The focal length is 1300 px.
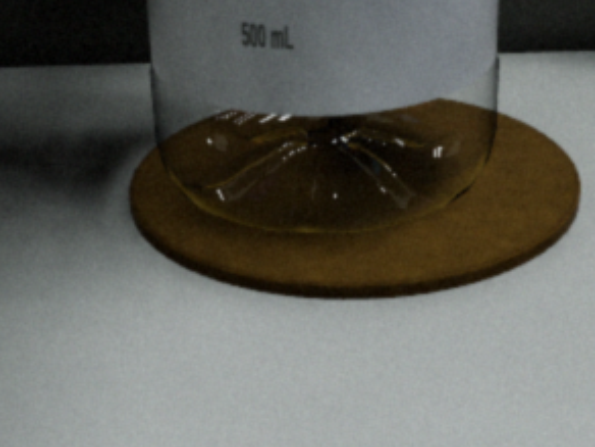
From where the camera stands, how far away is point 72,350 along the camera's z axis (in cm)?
21.2

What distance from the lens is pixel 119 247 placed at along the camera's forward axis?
0.797ft

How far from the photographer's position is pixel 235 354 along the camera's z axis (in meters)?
0.209

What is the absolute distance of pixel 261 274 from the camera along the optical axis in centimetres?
22.5

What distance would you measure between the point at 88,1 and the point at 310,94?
0.124 metres

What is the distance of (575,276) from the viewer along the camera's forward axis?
0.227m

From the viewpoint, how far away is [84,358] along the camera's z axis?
0.209 metres

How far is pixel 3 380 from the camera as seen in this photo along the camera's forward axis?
20.5cm

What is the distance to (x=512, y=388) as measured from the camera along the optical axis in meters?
0.197

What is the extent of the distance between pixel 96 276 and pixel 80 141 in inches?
2.45

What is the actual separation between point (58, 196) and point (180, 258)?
0.135 feet

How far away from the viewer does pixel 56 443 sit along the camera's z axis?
0.621ft

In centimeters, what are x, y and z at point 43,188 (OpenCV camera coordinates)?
(-5.2, -0.7, 26.7)

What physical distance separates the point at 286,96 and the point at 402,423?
2.39 inches

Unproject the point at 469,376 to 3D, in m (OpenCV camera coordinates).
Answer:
(0.027, 0.024, 0.201)

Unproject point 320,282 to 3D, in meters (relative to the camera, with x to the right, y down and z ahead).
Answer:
(0.004, 0.010, 0.222)
